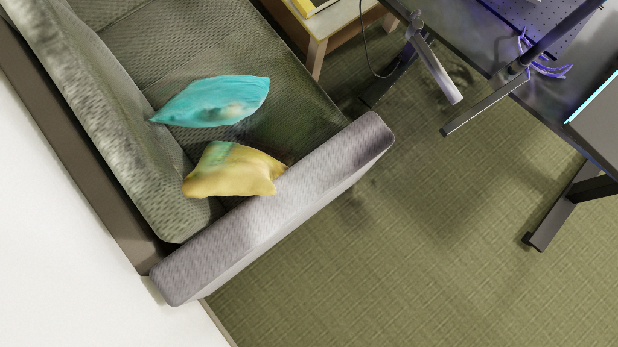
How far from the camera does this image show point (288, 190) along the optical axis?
3.879 feet

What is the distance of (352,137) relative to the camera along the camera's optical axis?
1.239 meters

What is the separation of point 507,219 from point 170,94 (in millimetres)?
1460

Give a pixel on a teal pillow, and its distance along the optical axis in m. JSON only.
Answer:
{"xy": [204, 94], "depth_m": 1.210}

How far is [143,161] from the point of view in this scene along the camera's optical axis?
3.448ft

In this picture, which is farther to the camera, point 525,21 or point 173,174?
point 525,21

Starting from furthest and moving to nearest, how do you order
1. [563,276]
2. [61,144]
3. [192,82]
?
[563,276]
[192,82]
[61,144]

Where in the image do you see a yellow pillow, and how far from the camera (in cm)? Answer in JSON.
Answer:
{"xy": [233, 159], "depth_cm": 122.1}

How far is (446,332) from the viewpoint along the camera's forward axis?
1756mm

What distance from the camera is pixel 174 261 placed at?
3.632 ft

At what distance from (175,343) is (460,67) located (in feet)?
5.525

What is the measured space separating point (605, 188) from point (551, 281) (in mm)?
454

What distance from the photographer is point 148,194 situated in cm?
103.2

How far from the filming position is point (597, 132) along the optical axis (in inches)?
41.20

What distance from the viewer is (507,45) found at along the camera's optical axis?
122.2 cm

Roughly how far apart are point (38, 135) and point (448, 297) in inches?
61.51

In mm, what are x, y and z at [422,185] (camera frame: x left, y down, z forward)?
(-492, 51, 1885)

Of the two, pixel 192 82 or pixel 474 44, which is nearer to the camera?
pixel 474 44

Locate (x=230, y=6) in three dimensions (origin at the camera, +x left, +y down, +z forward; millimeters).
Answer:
(280, -593, 1550)
